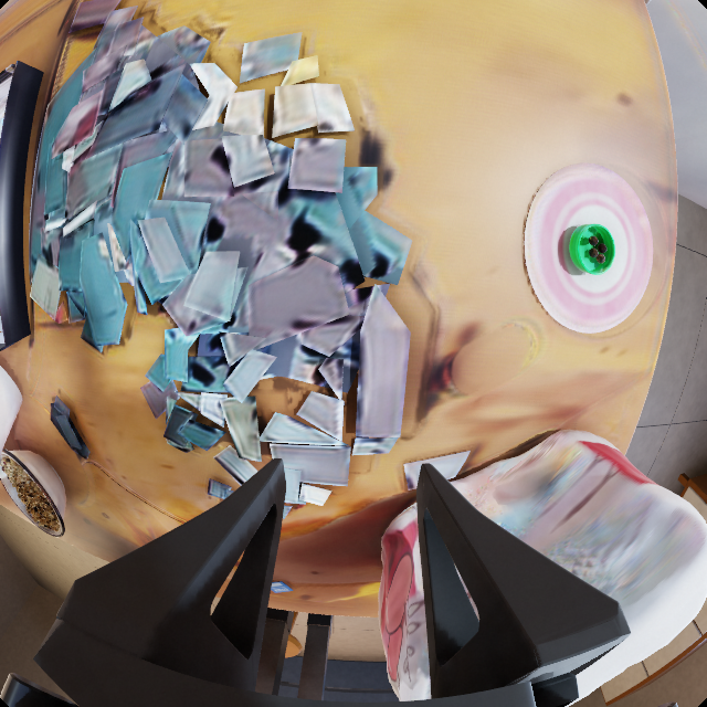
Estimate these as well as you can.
Tell me how far it is between the surface at (12, 445) and the pink round mat at (554, 265). Use cm. Reply in plain English. Answer: It comes to 56.2cm.
the depth at the surface at (254, 649)? Use cm. Reply in plain English. Answer: The depth is 6.5cm.
Does the camera see the mauve-grey square scrap at (316, 170) from a shorter distance than the surface at (90, 296)? Reply YES or NO. Answer: YES
How much larger is the depth of the surface at (12, 445) than that of the pink round mat at (554, 265)? Use cm. Reply in plain English. Answer: 8.3cm behind.
how far away is the surface at (108, 60) from the camera in this shot
Use cm. Reply in plain English. Answer: 12.5cm or so.
How far does the surface at (591, 82) lie from the point of view of this shot? Use cm. Reply in plain English. Answer: That's 12.8cm.
Tell me how far into the scene the surface at (310, 202) sits, measured from the camera. Use cm. Reply in plain English. Answer: Its depth is about 16.1cm.
Compute the norm of the vector from the surface at (591, 82) to the mauve-grey square scrap at (316, 170). Use cm. Reply in plain English. Answer: Somewhere around 18.9cm.
